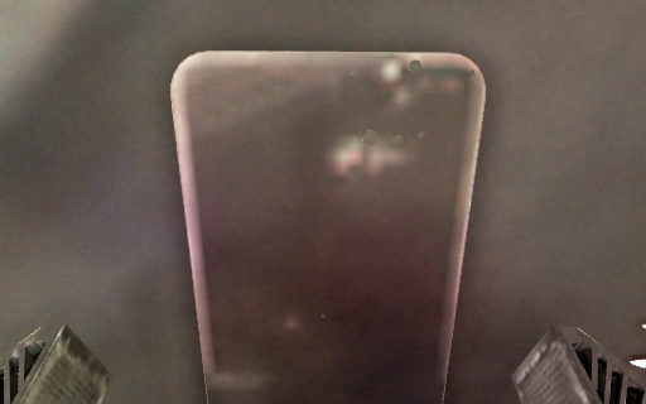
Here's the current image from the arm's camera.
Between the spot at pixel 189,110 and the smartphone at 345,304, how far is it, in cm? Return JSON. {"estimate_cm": 7.0}
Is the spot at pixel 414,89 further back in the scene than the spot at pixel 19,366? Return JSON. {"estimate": true}
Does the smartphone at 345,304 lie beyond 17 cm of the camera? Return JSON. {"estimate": false}
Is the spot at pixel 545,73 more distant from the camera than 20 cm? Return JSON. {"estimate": false}
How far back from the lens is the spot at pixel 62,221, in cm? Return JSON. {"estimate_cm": 10.9}
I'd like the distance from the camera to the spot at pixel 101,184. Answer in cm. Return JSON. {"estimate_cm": 10.5}
